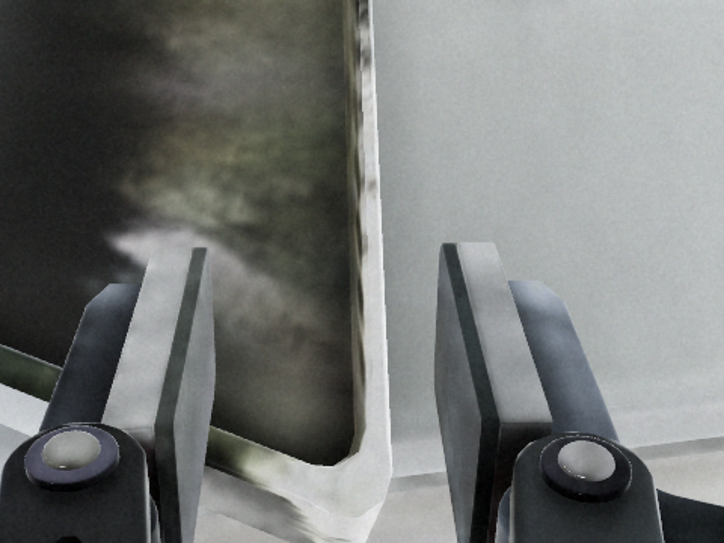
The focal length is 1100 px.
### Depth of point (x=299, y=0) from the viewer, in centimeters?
Maybe 20.5 centimeters.

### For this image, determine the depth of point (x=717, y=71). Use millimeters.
Somewhere near 247 millimeters.

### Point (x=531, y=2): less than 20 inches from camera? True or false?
True

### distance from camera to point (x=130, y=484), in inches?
Close to 3.5 inches.

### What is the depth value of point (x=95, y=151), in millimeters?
I'd say 195 millimeters.

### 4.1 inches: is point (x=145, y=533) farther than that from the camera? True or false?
False

